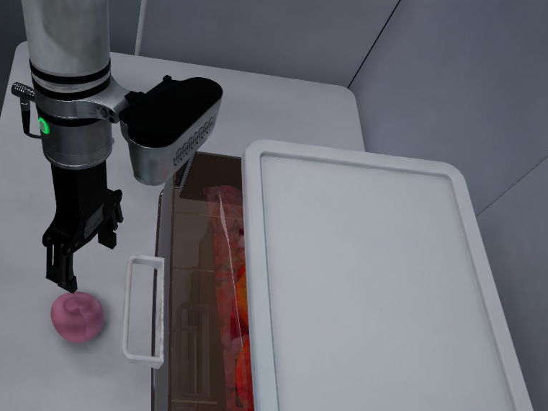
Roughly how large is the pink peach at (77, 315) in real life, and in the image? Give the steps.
Real span ≈ 6.3 cm
Edge pixels: (54, 327), (101, 304)
Span in pixels = √((101 - 54)² + (327 - 304)²) = 52 px
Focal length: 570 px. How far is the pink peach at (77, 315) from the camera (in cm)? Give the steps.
Depth = focal length · real span / span in pixels = 570 · 6.3 / 52 = 69.1 cm
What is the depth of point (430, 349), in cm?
48.7
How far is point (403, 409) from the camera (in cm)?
45.5
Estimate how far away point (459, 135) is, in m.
0.746
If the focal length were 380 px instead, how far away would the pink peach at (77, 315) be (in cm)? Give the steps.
Depth = focal length · real span / span in pixels = 380 · 6.3 / 52 = 46.0 cm
